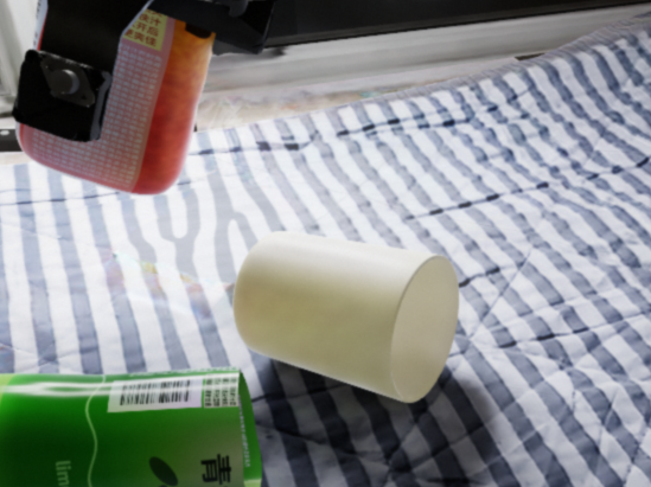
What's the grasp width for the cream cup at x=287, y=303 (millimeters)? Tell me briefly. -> About 68mm.
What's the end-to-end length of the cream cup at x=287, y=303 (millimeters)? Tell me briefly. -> close to 115mm
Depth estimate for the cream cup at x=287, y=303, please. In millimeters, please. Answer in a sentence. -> The cream cup at x=287, y=303 sits about 390mm away.
